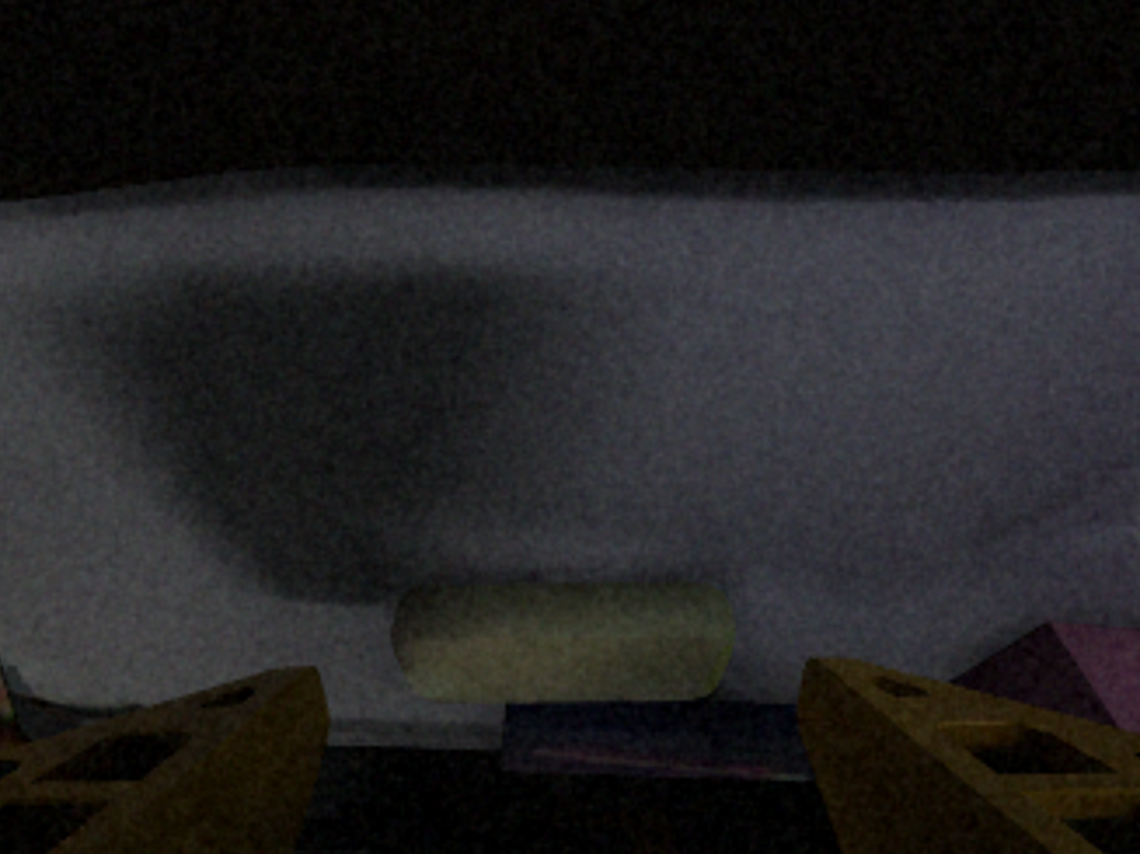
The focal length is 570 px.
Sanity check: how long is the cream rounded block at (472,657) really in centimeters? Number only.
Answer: 5.7
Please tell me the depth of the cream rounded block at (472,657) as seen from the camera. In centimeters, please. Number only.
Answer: 9.7
